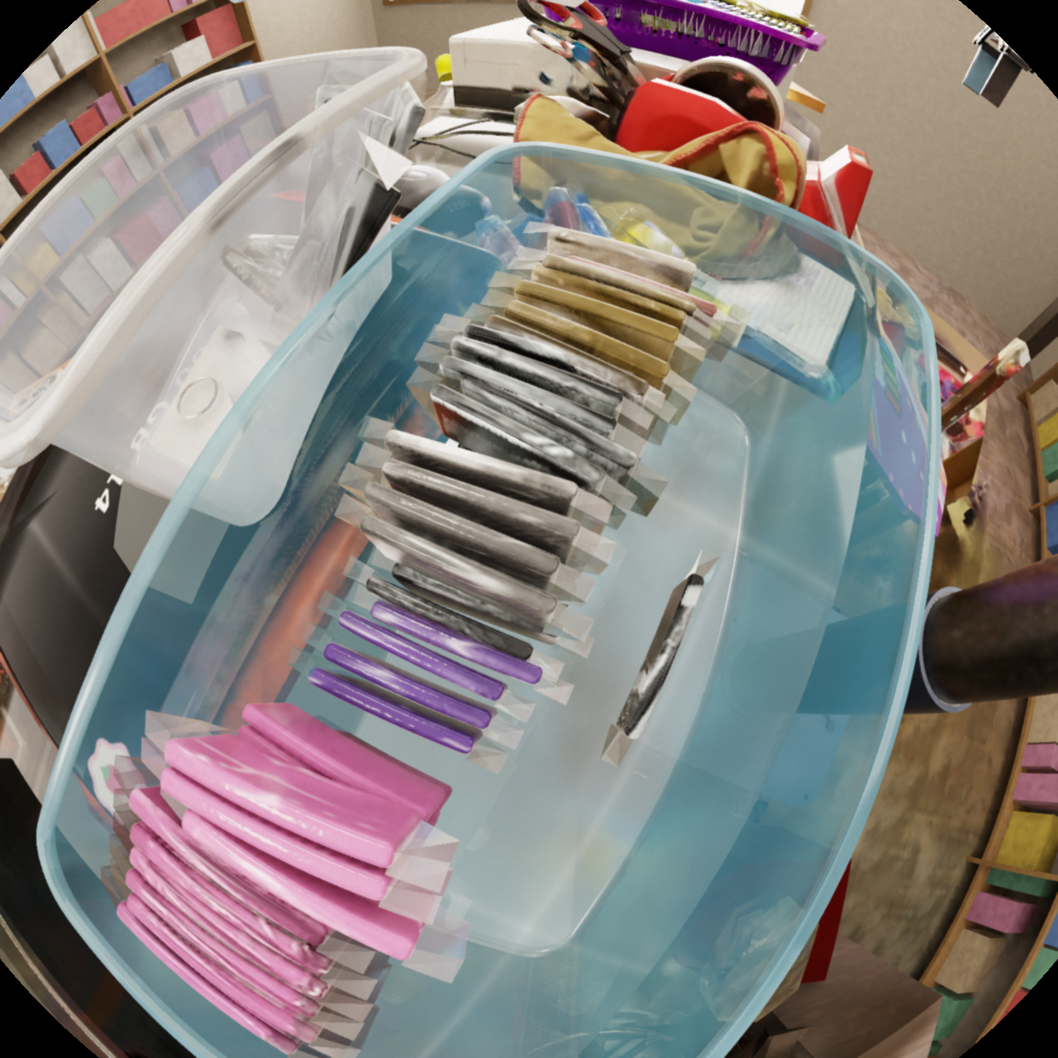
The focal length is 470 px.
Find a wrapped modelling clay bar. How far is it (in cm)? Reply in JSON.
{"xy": [479, 534], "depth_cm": 14.1}
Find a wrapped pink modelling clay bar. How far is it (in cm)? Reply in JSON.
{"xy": [229, 779], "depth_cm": 8.6}
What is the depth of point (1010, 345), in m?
0.53
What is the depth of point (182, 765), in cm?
8.6
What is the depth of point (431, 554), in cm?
14.1
